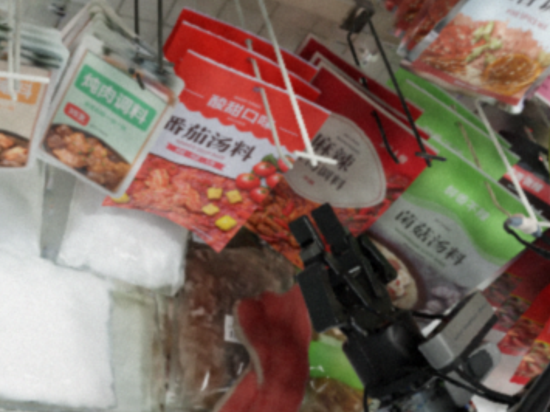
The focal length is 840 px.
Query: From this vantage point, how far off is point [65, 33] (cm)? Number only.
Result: 78
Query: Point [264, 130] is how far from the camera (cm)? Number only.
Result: 83
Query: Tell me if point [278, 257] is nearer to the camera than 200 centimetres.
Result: Yep.
